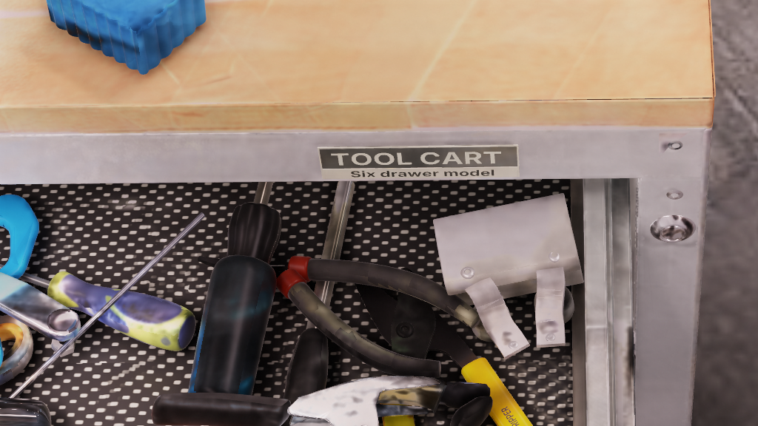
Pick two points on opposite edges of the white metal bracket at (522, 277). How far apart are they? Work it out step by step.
Real span ≈ 6.4 cm
Edge pixels: (447, 293), (580, 266)
Span in the image = √((580 − 447)² + (293 − 266)²) = 136 px
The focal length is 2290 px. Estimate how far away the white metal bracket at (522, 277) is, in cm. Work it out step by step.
Distance from the camera = focal length × real span ÷ span in the image = 2290 × 6.4 ÷ 136 = 107.8 cm
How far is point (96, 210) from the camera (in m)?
1.16
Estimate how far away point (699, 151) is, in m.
1.05
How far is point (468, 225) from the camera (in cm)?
109.4
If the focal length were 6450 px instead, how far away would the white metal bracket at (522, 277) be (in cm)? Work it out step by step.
Distance from the camera = focal length × real span ÷ span in the image = 6450 × 6.4 ÷ 136 = 303.5 cm
